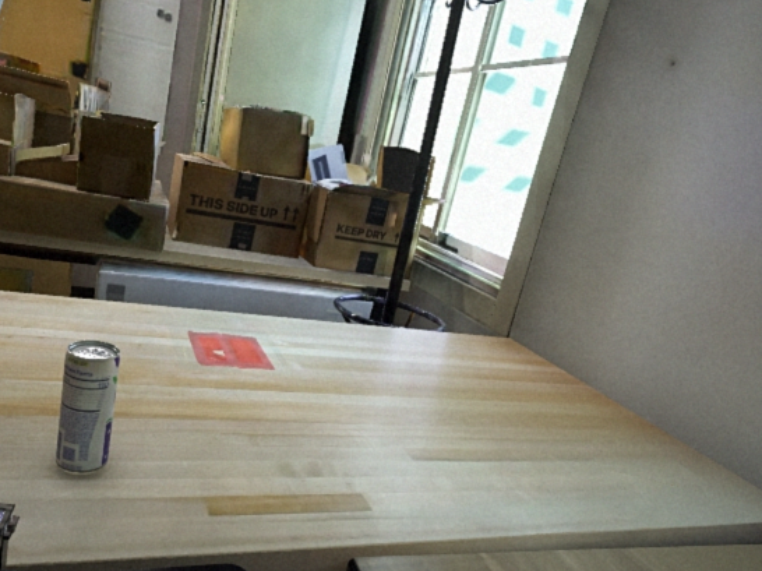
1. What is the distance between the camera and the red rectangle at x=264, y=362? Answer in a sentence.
The red rectangle at x=264, y=362 has a depth from the camera of 103 centimetres.
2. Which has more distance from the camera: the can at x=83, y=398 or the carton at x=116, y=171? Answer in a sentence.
Of the carton at x=116, y=171 and the can at x=83, y=398, the one sitting further away is the carton.
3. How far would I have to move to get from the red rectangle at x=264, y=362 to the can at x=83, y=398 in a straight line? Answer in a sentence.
The direct distance between the red rectangle at x=264, y=362 and the can at x=83, y=398 works out to 46 centimetres.
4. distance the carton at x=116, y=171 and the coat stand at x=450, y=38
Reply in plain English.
Straight-line distance, the carton at x=116, y=171 to the coat stand at x=450, y=38: 95 centimetres.
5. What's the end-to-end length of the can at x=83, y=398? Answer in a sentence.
The actual length of the can at x=83, y=398 is close to 14 centimetres.
